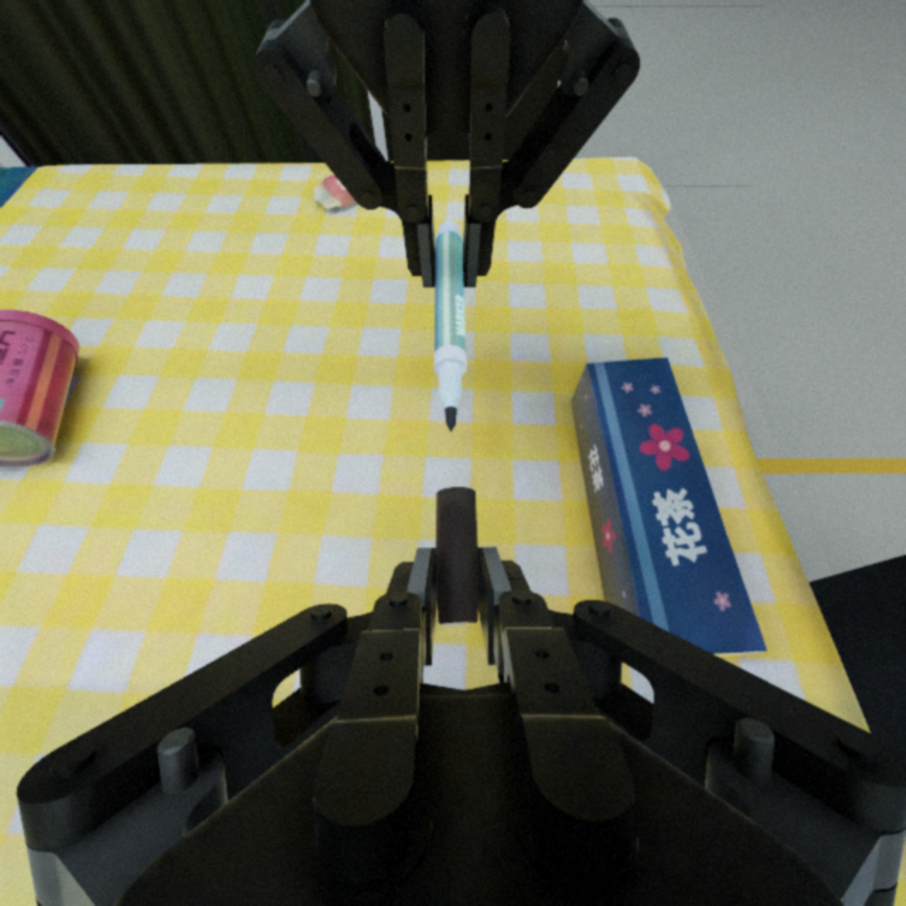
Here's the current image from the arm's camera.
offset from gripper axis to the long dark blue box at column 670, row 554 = right 10.3 cm and down 1.2 cm
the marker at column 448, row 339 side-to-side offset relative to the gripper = left 0.3 cm
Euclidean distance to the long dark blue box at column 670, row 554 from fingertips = 11.7 cm
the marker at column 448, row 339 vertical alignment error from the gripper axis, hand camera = up 8.9 cm
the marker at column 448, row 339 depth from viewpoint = 19.5 cm
